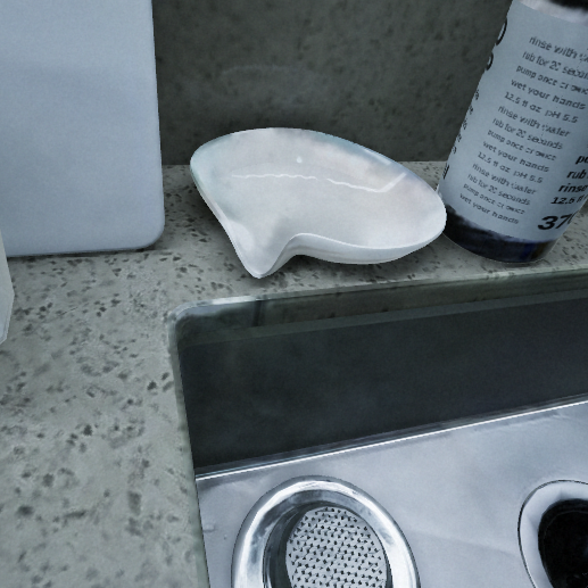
From the lens, the spot at (x=276, y=57) is about 25.8 centimeters away.
Of the spot at (x=65, y=99) and the spot at (x=190, y=19), the shallower in depth is the spot at (x=65, y=99).
As for the spot at (x=471, y=125) and the spot at (x=160, y=396), the farther away is the spot at (x=471, y=125).
In the comparison between the spot at (x=362, y=47) and the spot at (x=441, y=495), the closer to the camera is the spot at (x=362, y=47).
